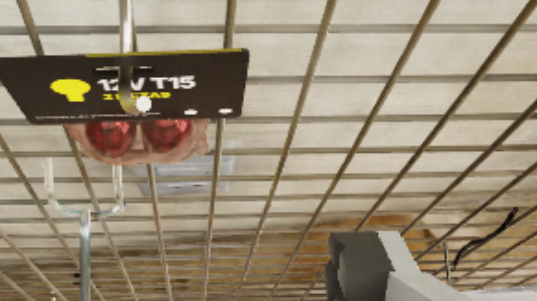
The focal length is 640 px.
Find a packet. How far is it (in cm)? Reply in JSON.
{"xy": [176, 82], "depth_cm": 15.4}
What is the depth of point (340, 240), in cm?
13.7
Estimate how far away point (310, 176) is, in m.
0.252
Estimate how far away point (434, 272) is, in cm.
41.0
